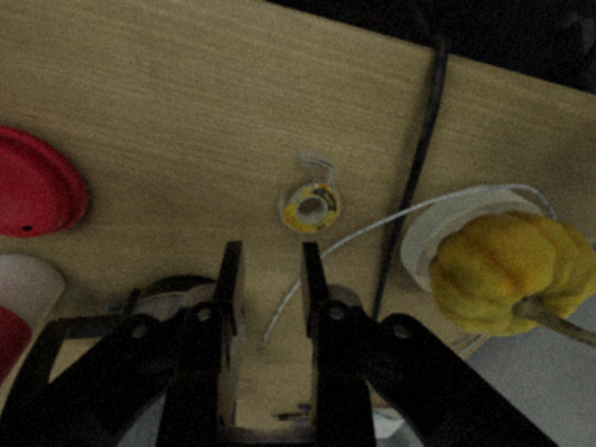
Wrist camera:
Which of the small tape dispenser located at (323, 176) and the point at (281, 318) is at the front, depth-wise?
The small tape dispenser located at (323, 176).
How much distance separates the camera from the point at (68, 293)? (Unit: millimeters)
About 272 millimeters.
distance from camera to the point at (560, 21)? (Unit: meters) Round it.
About 0.94 meters.
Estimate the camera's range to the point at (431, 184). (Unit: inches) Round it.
About 10 inches.
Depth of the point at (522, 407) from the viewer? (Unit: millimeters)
About 429 millimeters.
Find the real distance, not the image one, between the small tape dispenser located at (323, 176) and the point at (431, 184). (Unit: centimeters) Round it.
About 12 centimeters.
